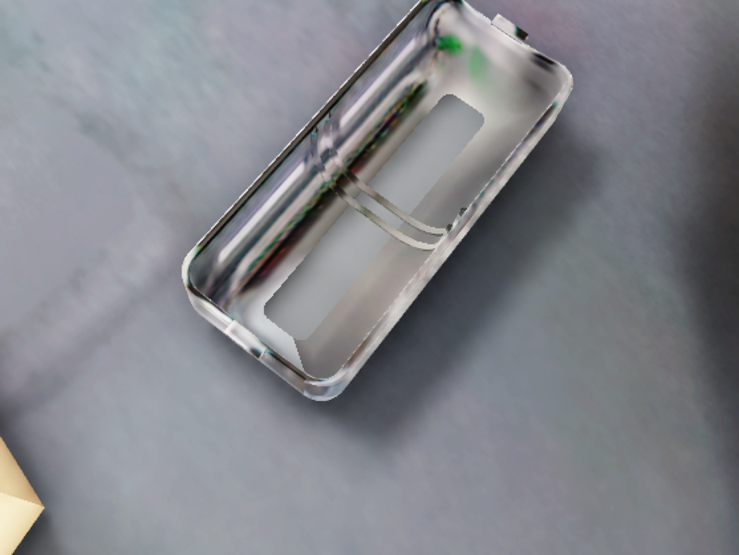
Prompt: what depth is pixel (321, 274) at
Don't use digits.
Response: Twenty-three centimetres

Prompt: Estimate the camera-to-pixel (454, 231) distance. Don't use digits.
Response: Twenty-one centimetres

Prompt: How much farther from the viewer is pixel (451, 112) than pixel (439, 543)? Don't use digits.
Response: Four centimetres

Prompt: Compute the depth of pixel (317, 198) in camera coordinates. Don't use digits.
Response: Twenty-three centimetres

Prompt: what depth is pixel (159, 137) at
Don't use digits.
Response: Twenty-four centimetres

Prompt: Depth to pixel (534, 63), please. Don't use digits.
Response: Twenty-three centimetres

